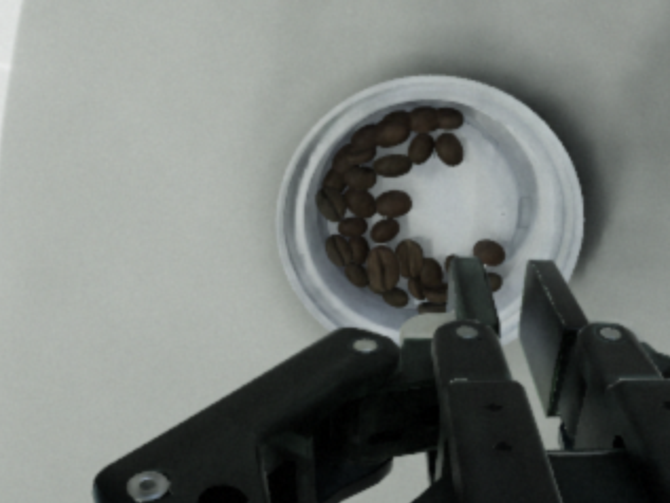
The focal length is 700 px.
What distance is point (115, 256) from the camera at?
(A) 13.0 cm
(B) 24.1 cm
(B) 24.1 cm
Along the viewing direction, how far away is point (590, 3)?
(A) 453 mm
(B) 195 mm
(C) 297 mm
(B) 195 mm
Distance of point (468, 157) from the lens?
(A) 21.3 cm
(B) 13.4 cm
(A) 21.3 cm
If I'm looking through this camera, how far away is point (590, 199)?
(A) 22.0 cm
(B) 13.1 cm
(A) 22.0 cm
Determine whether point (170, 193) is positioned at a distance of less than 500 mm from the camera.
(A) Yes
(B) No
(A) Yes
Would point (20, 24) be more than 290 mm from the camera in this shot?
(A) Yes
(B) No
(B) No
